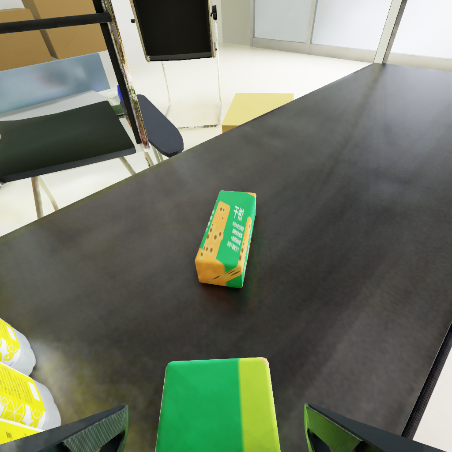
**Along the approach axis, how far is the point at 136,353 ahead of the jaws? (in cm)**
12 cm.

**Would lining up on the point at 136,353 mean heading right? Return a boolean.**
False

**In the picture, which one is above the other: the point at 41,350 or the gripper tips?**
The point at 41,350.

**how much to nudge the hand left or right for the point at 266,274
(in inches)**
2 in to the right.

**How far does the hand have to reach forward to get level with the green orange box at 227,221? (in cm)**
17 cm.

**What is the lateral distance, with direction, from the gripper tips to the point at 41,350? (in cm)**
18 cm to the left.

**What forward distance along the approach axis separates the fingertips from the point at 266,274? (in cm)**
17 cm.

